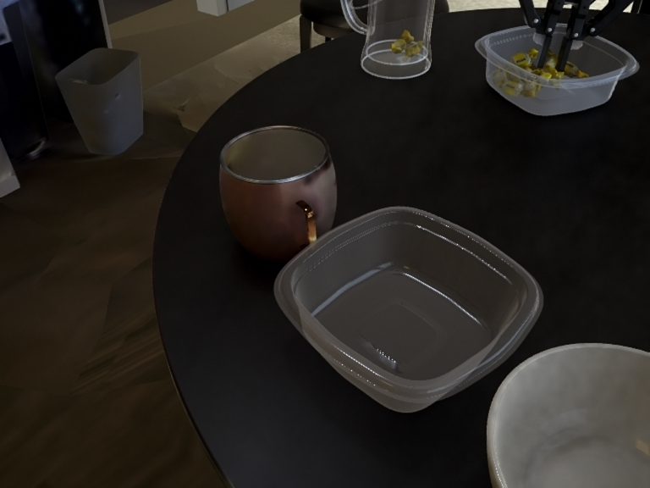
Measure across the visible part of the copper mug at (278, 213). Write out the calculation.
Actual size ≈ 12.3 cm
Edges: (278, 125), (278, 262)
Size in pixels = 262 − 125 = 137 px
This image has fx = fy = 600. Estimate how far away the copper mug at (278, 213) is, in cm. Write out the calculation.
Depth = focal length × actual size / size in pixels = 600 × 12.3 / 137 = 53.9 cm
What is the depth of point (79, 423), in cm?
127.1
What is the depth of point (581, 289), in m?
0.522
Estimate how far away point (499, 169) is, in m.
0.663
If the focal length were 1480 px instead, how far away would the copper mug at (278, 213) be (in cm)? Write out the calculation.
Depth = focal length × actual size / size in pixels = 1480 × 12.3 / 137 = 132.9 cm
